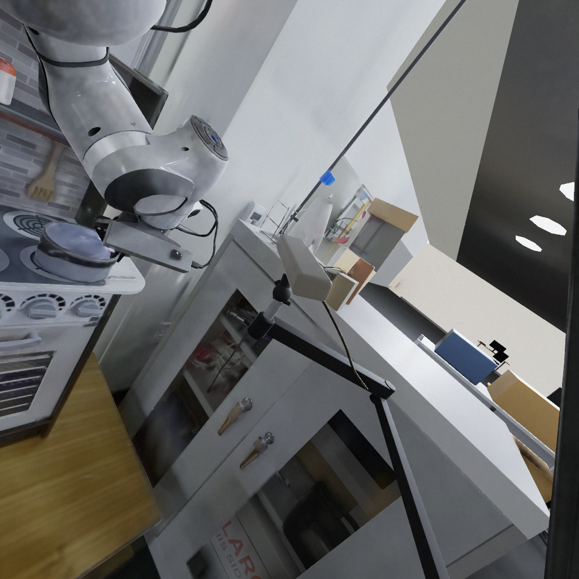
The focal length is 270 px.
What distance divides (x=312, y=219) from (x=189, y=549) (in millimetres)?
1048

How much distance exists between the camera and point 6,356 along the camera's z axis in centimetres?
51.2

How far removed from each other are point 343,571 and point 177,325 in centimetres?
77.5

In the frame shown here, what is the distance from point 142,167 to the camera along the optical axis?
312mm

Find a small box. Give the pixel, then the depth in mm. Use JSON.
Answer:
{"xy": [341, 283], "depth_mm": 646}

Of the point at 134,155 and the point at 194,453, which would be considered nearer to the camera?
the point at 134,155

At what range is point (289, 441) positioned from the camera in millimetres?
681

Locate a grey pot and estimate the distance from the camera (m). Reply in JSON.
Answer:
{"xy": [87, 264], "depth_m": 0.494}

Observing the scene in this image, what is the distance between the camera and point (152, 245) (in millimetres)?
438

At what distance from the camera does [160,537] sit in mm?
894

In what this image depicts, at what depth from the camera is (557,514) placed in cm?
4.3

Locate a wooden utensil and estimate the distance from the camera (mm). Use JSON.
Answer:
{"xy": [45, 190], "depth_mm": 596}

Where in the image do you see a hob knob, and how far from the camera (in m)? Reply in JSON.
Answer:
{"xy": [78, 308], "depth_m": 0.529}

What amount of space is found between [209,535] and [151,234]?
34.43 inches

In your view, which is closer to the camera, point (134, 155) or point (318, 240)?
point (134, 155)

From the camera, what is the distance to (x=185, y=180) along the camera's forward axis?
363mm

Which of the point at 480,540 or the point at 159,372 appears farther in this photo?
the point at 159,372

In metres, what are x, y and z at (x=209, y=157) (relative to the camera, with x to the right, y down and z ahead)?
(-0.107, -0.176, 0.363)

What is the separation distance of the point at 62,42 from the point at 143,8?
6.76 inches

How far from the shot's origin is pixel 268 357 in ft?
2.399

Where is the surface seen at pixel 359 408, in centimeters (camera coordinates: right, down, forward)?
(15.4, 26.2, 59.9)
